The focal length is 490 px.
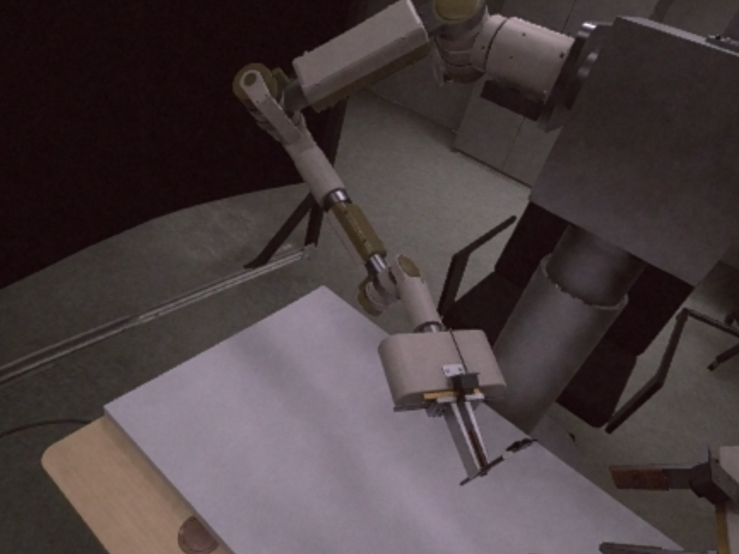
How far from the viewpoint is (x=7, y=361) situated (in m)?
1.53

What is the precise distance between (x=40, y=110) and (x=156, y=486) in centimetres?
146.6

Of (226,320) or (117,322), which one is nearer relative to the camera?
(117,322)

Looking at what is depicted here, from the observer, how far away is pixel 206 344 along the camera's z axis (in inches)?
69.99

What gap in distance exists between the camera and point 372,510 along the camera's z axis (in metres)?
0.71

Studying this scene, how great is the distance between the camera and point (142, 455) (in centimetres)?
70.6

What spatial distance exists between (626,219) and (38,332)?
1780 millimetres

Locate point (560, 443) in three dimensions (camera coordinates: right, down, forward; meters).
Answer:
(0.511, 0.449, 1.312)

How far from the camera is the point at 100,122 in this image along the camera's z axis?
5.987ft

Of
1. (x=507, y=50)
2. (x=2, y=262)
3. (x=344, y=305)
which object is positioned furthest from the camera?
(x=2, y=262)

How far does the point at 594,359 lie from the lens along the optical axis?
5.090ft

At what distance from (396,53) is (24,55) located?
132.5 centimetres

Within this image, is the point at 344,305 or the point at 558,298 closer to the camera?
the point at 558,298

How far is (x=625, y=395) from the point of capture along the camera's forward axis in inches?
83.27

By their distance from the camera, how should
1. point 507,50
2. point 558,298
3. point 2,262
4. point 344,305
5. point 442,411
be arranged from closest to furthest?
point 442,411 → point 507,50 → point 558,298 → point 344,305 → point 2,262

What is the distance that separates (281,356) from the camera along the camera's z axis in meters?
0.90

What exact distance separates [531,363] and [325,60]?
24.95 inches

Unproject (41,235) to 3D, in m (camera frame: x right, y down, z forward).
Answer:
(-1.214, -0.153, 1.802)

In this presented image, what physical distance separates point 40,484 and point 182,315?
731mm

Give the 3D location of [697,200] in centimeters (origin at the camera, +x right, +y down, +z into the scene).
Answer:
(43.1, -10.0, 65.2)

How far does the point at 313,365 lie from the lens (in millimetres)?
905

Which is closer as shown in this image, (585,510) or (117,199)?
(585,510)

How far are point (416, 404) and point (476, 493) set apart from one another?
11.13 inches
